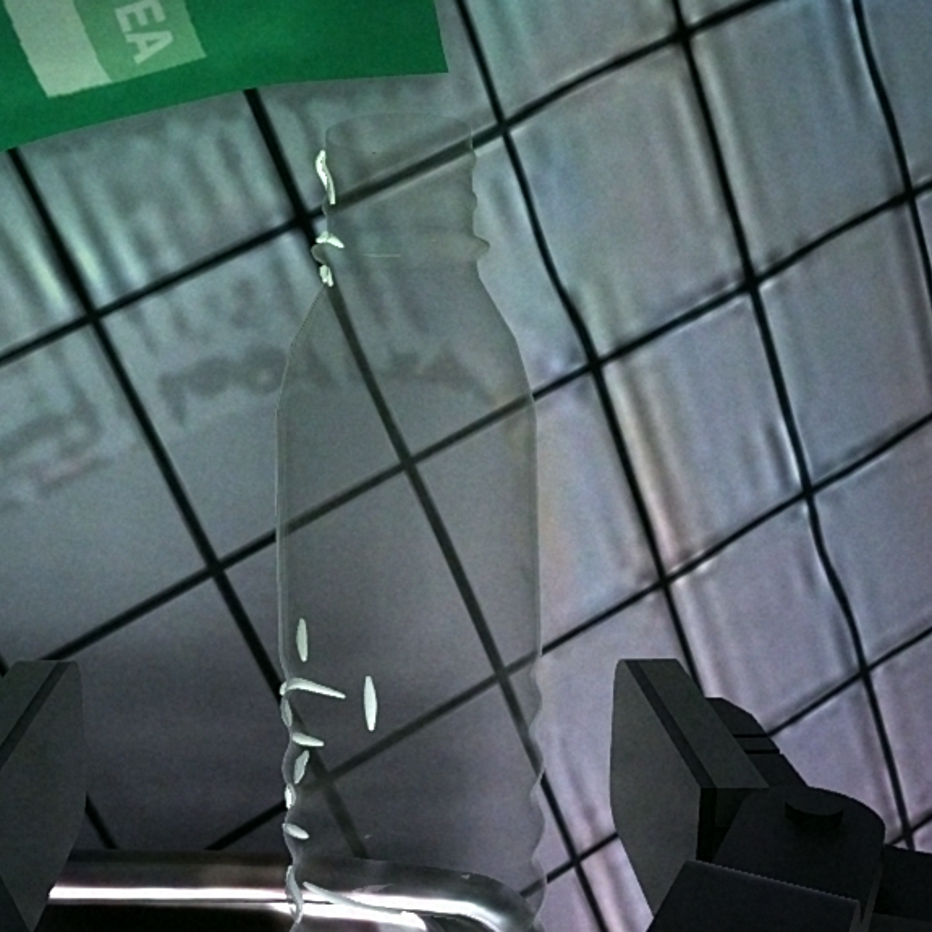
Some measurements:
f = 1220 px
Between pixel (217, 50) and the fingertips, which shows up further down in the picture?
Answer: the fingertips
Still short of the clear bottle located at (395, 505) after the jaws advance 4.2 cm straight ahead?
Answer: no
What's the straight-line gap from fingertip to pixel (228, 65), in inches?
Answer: 4.0 in
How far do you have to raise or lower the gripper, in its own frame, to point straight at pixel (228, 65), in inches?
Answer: up 3.3 in
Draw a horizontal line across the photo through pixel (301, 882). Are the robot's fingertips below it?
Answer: no
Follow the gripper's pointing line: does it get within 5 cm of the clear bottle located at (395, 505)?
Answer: yes
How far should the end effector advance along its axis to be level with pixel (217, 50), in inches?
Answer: 2.1 in
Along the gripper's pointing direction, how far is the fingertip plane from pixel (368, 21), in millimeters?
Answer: 61 mm
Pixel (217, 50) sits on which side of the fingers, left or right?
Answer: left
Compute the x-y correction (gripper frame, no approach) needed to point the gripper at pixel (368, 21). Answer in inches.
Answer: right 0.1 in; up 3.6 in
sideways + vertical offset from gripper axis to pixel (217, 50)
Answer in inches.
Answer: left 0.8 in; up 3.4 in
